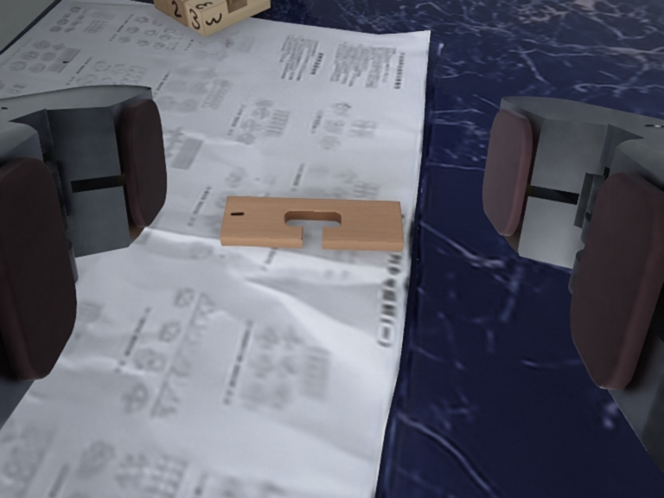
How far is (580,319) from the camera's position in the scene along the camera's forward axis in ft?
0.270

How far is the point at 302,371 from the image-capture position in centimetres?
21.6

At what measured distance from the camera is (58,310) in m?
0.077

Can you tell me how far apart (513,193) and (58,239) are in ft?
0.315

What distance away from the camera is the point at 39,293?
0.231 feet

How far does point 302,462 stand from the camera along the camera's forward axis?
7.63 inches

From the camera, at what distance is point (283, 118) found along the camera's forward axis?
0.316 metres

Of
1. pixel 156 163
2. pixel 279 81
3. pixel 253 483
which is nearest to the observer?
pixel 156 163

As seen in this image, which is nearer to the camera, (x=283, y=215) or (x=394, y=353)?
(x=394, y=353)

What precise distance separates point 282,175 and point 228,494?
16.6cm

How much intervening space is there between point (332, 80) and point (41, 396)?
0.825 feet

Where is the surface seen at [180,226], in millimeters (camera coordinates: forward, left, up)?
(259, 78, 12)

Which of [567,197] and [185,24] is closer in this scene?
[567,197]

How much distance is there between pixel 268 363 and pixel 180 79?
0.707ft

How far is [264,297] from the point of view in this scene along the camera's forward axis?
23.5 centimetres

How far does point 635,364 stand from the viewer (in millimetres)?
67

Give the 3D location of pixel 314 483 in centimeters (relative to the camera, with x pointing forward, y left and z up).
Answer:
(19.0, 0.7, -8.9)

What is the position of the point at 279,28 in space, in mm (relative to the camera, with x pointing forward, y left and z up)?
(378, 39, 166)

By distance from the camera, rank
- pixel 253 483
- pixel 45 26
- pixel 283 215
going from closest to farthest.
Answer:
pixel 253 483 < pixel 283 215 < pixel 45 26

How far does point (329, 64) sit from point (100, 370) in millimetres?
249

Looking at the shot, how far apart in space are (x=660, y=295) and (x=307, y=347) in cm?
17.1

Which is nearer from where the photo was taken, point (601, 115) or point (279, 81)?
point (601, 115)

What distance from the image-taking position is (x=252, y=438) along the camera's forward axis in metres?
0.199
